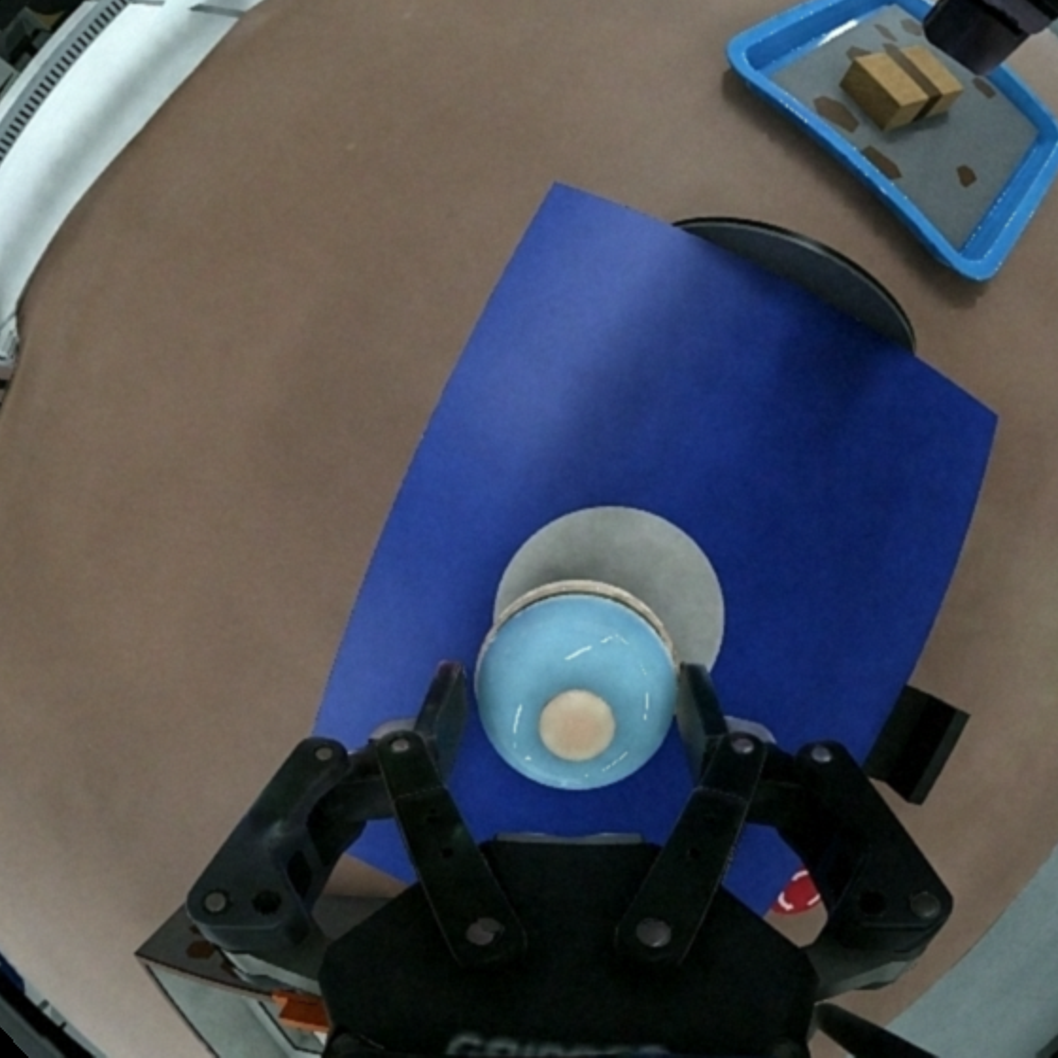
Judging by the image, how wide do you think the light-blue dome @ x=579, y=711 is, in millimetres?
Roughly 58mm.
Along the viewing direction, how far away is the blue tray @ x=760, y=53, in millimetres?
Its depth is about 292mm.
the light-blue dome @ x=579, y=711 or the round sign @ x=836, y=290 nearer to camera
Looks like the light-blue dome.
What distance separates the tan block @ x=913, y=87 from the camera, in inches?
Maybe 10.3in.
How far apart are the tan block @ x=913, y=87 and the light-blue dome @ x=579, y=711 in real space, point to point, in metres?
Just about 0.484m.
